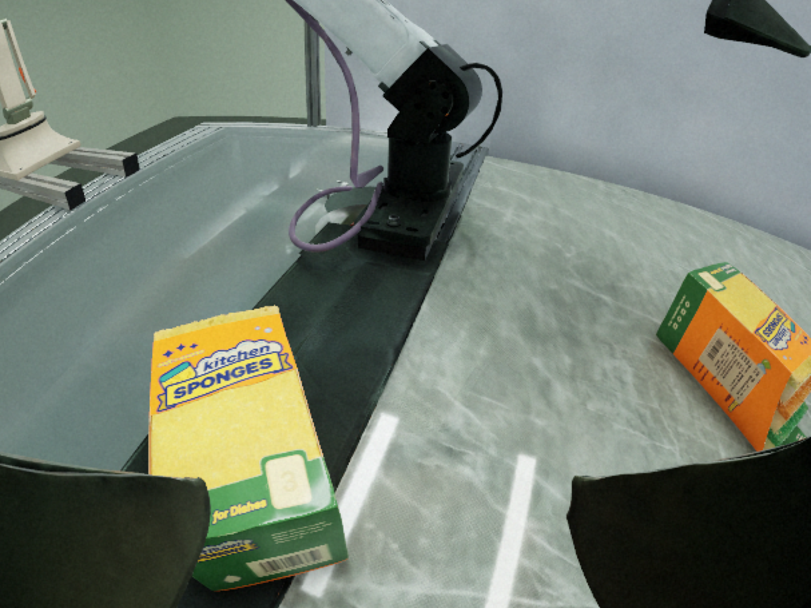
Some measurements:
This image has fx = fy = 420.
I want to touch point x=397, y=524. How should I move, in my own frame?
5 mm right, 106 mm down and 81 mm forward

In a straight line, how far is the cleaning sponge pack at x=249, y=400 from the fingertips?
107 mm

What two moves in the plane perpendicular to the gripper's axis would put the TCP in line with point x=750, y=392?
254 mm right and 66 mm down

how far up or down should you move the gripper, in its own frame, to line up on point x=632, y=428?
91 mm down

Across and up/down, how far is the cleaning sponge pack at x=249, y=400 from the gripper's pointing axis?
59 mm left and 33 mm down

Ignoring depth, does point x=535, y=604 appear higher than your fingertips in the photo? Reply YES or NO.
NO

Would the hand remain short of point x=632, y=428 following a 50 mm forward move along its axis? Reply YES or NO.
YES

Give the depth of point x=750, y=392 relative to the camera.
215 mm

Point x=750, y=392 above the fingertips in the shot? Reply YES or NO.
YES

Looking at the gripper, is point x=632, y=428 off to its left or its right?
right

